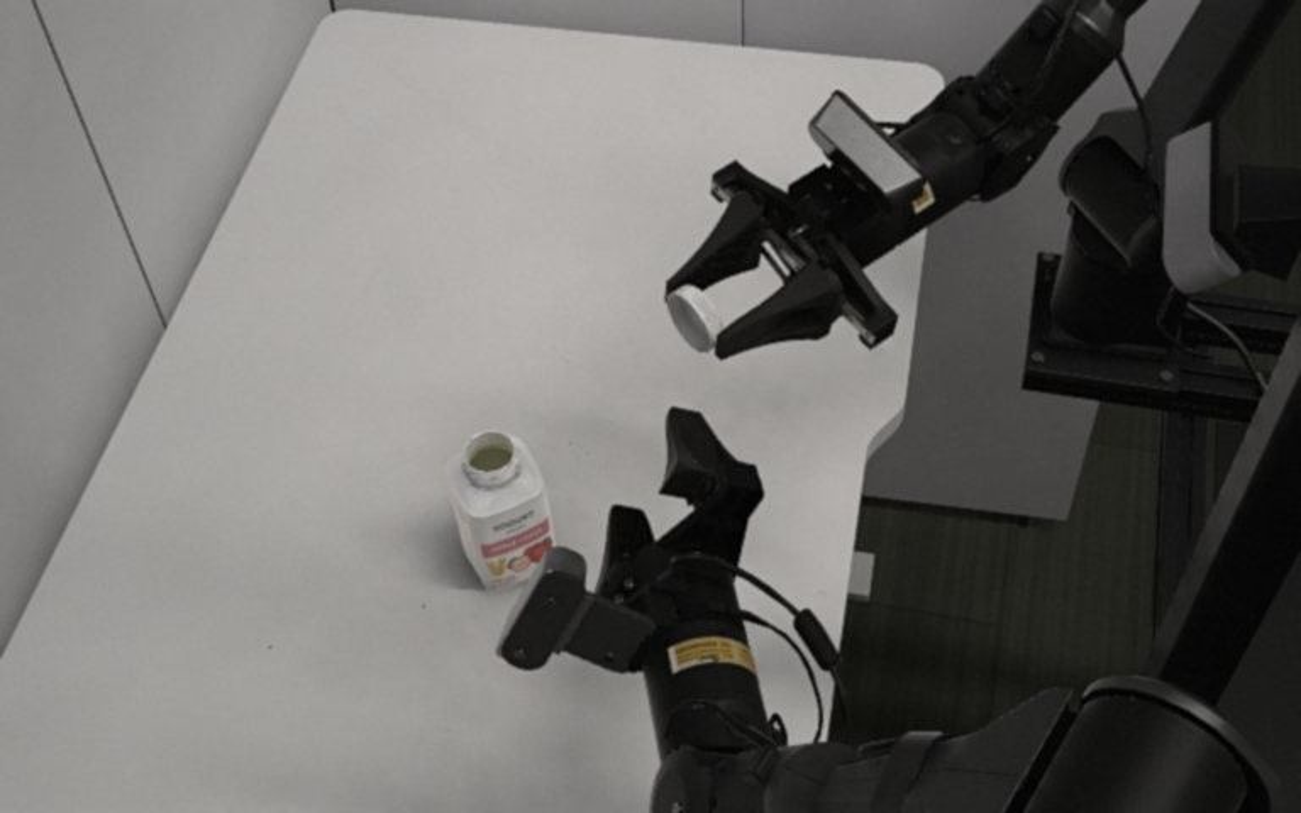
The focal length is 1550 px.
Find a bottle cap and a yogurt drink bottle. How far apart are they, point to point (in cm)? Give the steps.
Bottle cap: at (697, 324), depth ≈ 90.1 cm
Yogurt drink bottle: at (503, 549), depth ≈ 106.2 cm
Gap in the image plane ≈ 19.4 cm
Depth gap = 106.2 − 90.1 = 16.1 cm
Straight-line distance = √(gap in the image plane² + depth gap²) = √(19.4² + 16.1²) = 25.2 cm
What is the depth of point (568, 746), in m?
1.026
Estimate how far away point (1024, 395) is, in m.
1.790
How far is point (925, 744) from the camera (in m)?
0.587
